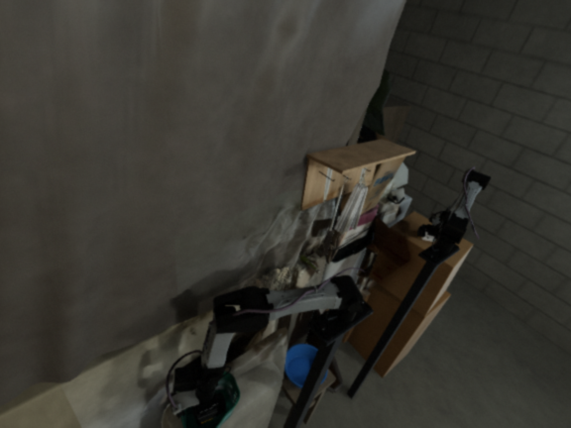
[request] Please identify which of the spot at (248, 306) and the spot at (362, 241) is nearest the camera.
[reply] spot at (248, 306)
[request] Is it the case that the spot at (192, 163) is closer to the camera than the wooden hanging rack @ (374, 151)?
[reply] yes
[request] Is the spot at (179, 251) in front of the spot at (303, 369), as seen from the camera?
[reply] yes
